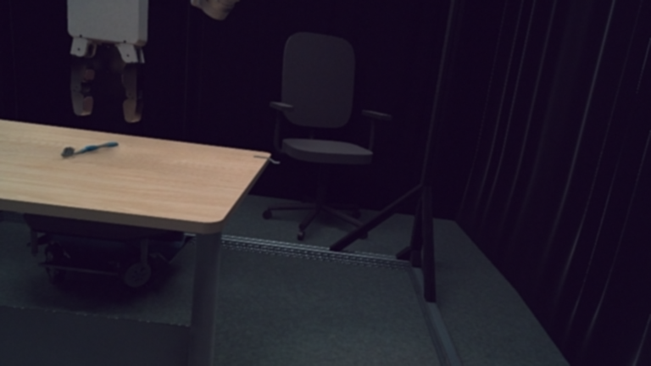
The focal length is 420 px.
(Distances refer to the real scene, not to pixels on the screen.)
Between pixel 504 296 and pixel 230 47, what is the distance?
7.225 ft

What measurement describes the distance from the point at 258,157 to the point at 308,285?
86.5 cm

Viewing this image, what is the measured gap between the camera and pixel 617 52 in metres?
1.472

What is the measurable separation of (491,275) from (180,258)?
4.903 ft

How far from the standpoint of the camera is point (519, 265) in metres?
1.960

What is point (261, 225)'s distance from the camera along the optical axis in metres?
2.423

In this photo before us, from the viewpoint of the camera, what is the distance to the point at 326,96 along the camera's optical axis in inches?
102.78

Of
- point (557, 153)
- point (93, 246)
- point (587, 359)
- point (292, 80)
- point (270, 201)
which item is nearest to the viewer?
point (587, 359)

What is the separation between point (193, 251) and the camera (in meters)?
1.986

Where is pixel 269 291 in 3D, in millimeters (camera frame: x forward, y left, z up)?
(1692, 226, -437)

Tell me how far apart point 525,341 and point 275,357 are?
921 mm

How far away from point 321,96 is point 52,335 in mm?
2040

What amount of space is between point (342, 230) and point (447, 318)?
38.19 inches

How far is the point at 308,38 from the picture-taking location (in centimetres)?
253.3

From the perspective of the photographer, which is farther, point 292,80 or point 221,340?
point 292,80

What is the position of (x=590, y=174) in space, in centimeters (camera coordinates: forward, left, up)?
(155.3, -97.5, 3.3)

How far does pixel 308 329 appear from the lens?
4.822 ft

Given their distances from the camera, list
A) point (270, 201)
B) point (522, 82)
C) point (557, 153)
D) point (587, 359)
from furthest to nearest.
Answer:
point (270, 201)
point (522, 82)
point (557, 153)
point (587, 359)

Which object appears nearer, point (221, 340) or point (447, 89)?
point (221, 340)

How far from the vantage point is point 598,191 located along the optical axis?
4.725 feet

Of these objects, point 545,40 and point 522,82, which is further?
point 522,82

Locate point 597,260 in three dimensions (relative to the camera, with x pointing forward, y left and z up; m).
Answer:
(1.378, -0.887, -0.253)

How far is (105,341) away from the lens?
802 millimetres
